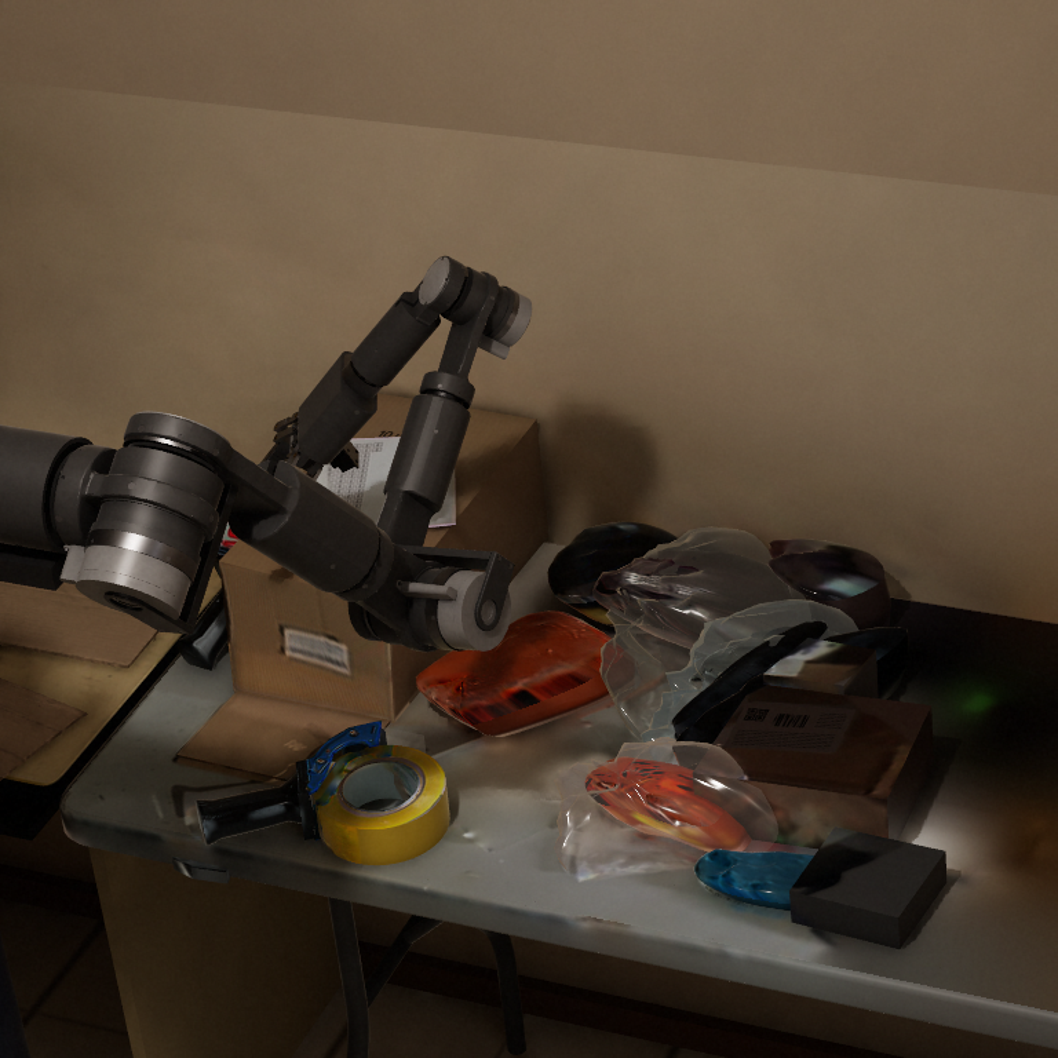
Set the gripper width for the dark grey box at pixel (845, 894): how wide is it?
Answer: Best guess: 13 centimetres.
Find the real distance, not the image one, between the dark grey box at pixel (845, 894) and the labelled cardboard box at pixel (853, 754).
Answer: About 18 centimetres, straight-line.
